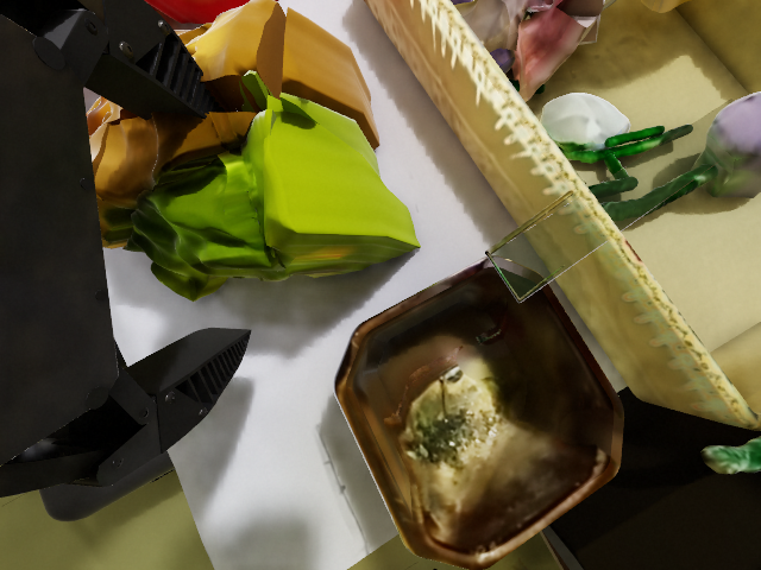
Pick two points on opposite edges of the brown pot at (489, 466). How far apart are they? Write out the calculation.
True size ~ 12.1 cm
Edges: (416, 293), (543, 529)
Apparent size = sqrt((543 - 416)**2 + (529 - 293)**2) = 268 px
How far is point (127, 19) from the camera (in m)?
0.086
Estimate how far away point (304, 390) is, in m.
0.206
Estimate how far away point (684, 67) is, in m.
0.229
